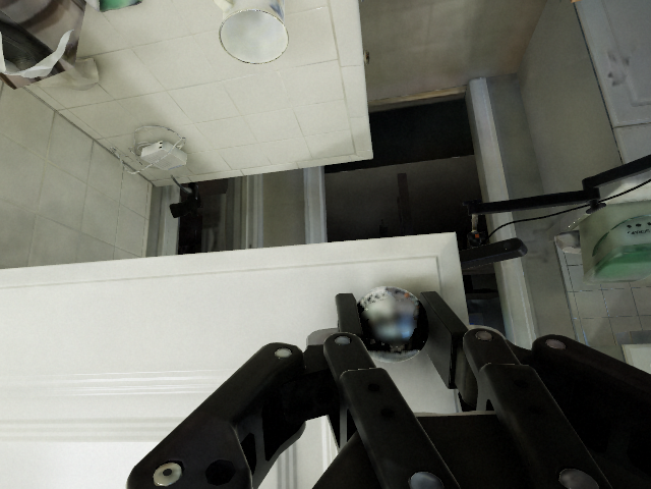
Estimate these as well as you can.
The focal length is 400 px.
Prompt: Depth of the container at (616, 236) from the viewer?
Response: approximately 137.5 centimeters

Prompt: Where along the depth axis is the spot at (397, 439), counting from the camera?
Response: approximately 7.7 centimeters

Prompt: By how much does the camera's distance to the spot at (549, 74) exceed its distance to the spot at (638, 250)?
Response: approximately 42.2 centimeters

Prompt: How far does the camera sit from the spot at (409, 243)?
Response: approximately 19.2 centimeters

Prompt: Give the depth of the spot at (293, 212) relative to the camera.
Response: approximately 210.2 centimeters

